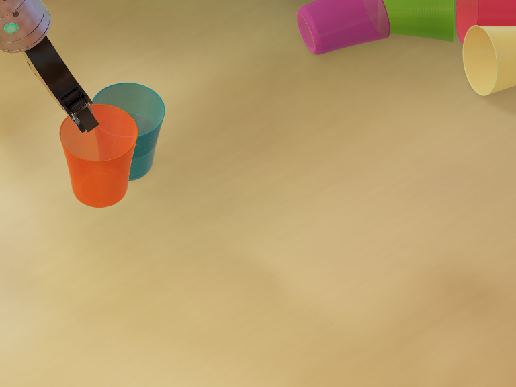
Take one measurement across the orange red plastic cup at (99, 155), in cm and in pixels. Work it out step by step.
Physical size ~ 6.8 cm
Endpoints: (67, 163), (134, 147)
Size in the image = sqrt((134 - 67)**2 + (163 - 147)**2) = 69 px
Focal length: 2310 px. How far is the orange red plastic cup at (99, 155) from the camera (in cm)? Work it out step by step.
Distance from the camera = focal length * physical size / size in the image = 2310 * 6.8 / 69 = 227.7 cm
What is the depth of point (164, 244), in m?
2.277
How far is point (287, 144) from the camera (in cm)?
236.9
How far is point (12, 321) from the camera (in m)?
2.209
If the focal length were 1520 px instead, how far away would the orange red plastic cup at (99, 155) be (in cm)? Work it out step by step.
Distance from the camera = focal length * physical size / size in the image = 1520 * 6.8 / 69 = 149.8 cm
